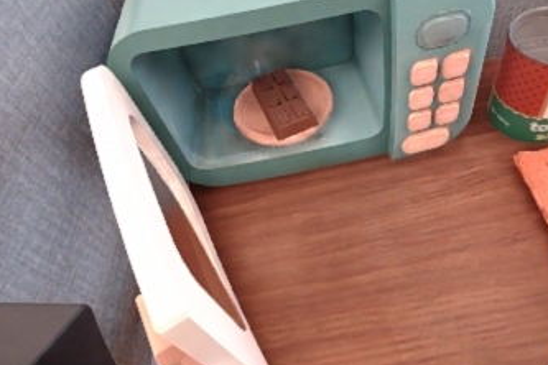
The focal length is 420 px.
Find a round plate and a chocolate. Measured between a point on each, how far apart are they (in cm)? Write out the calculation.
Round plate: pixel (244, 107), depth ≈ 34.6 cm
Chocolate: pixel (275, 97), depth ≈ 32.5 cm
Gap in the image plane ≈ 2.9 cm
Depth gap = 34.6 − 32.5 = 2.1 cm
Distance = √(gap in the image plane² + depth gap²) = √(2.9² + 2.1²) = 3.6 cm
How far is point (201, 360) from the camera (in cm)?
14.9
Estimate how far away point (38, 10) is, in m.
0.24
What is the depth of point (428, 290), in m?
0.27
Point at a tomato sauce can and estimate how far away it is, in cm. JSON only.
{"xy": [530, 91], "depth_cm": 29.6}
